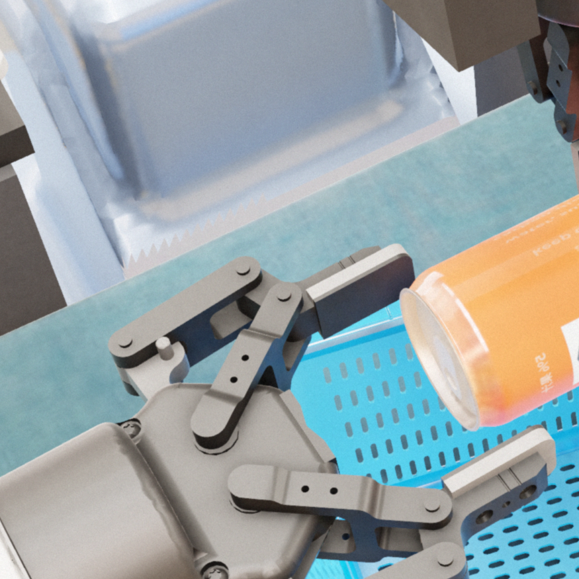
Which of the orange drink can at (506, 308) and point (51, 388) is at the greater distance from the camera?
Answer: point (51, 388)
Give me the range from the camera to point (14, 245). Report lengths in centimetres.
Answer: 106.0 cm
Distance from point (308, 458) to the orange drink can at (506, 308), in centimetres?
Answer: 7.9 cm
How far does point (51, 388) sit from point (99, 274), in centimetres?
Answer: 43.3 cm
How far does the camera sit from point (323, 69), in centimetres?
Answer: 115.3 cm
